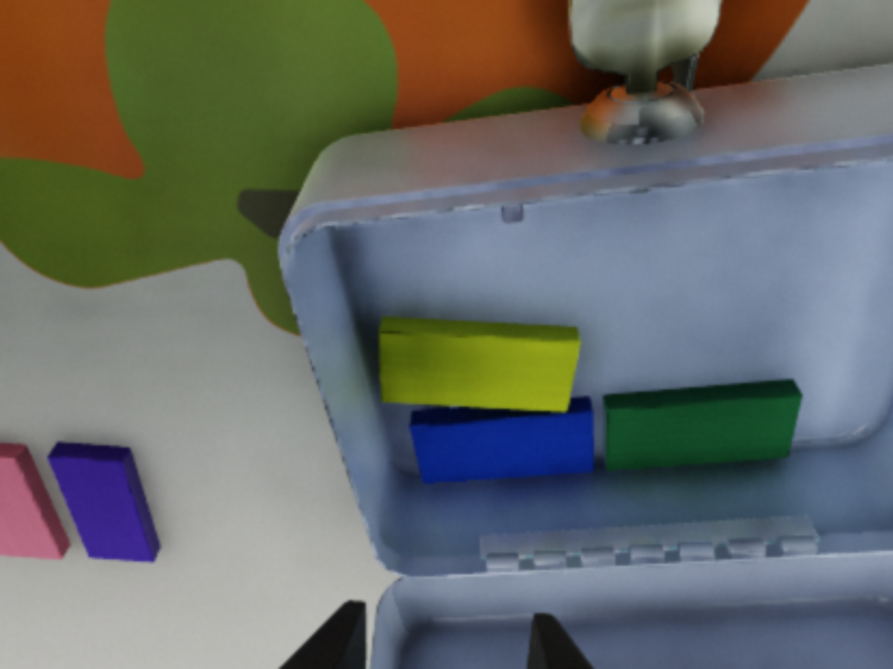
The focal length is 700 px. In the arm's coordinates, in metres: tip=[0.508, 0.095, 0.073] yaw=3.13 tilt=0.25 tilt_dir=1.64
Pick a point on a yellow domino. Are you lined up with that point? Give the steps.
Yellow domino: pixel (448, 379)
Where the gripper would land: (459, 372)
Gap right in the image ≈ -0.003 m
Gap up in the image ≈ -0.002 m
Image right, in the arm's axes = (cos(yaw), sin(yaw)) = (cos(3.13), sin(3.13)) = (-1.000, 0.012)
Image up, in the arm's axes = (-sin(yaw), cos(yaw)) = (-0.012, -1.000)
Move = gap right * image right + gap up * image up = -0.003 * (-1.000, 0.012) + (-0.002) * (-0.012, -1.000) = (0.003, 0.002) m
Target = tip + move = (0.508, 0.095) + (0.003, 0.002) = (0.511, 0.097) m
Distance to move = sqrt(0.003^2 + 0.002^2) = 0.004 m
Lined up (within 0.02 m)? 0.004 < 0.02, so yes
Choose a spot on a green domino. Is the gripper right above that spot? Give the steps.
Green domino: pixel (646, 422)
Where the gripper would land: (459, 372)
Gap right in the image ≈ 0.045 m
Gap up in the image ≈ -0.012 m
Image right, in the arm's axes = (cos(yaw), sin(yaw)) = (cos(3.13), sin(3.13)) = (-1.000, 0.012)
Image up, in the arm's axes = (-sin(yaw), cos(yaw)) = (-0.012, -1.000)
Move = gap right * image right + gap up * image up = 0.045 * (-1.000, 0.012) + (-0.012) * (-0.012, -1.000) = (-0.045, 0.013) m
Target = tip + move = (0.508, 0.095) + (-0.045, 0.013) = (0.463, 0.108) m
Distance to move = sqrt((-0.045)^2 + 0.013^2) = 0.047 m
Lined up (within 0.02 m)? 0.047 >= 0.02, so no
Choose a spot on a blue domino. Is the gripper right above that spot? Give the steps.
Blue domino: pixel (526, 439)
Where the gripper would land: (459, 372)
Gap right in the image ≈ 0.017 m
Gap up in the image ≈ -0.020 m
Image right, in the arm's axes = (cos(yaw), sin(yaw)) = (cos(3.13), sin(3.13)) = (-1.000, 0.012)
Image up, in the arm's axes = (-sin(yaw), cos(yaw)) = (-0.012, -1.000)
Move = gap right * image right + gap up * image up = 0.017 * (-1.000, 0.012) + (-0.020) * (-0.012, -1.000) = (-0.017, 0.020) m
Target = tip + move = (0.508, 0.095) + (-0.017, 0.020) = (0.491, 0.115) m
Distance to move = sqrt((-0.017)^2 + 0.020^2) = 0.026 m
Lined up (within 0.02 m)? 0.026 >= 0.02, so no
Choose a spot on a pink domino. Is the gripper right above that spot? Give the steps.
Pink domino: pixel (7, 495)
Where the gripper would land: (459, 372)
Gap right in the image ≈ -0.127 m
Gap up in the image ≈ -0.056 m
Image right, in the arm's axes = (cos(yaw), sin(yaw)) = (cos(3.13), sin(3.13)) = (-1.000, 0.012)
Image up, in the arm's axes = (-sin(yaw), cos(yaw)) = (-0.012, -1.000)
Move = gap right * image right + gap up * image up = -0.127 * (-1.000, 0.012) + (-0.056) * (-0.012, -1.000) = (0.128, 0.054) m
Target = tip + move = (0.508, 0.095) + (0.128, 0.054) = (0.636, 0.149) m
Distance to move = sqrt(0.128^2 + 0.054^2) = 0.139 m
Lined up (within 0.02 m)? 0.139 >= 0.02, so no
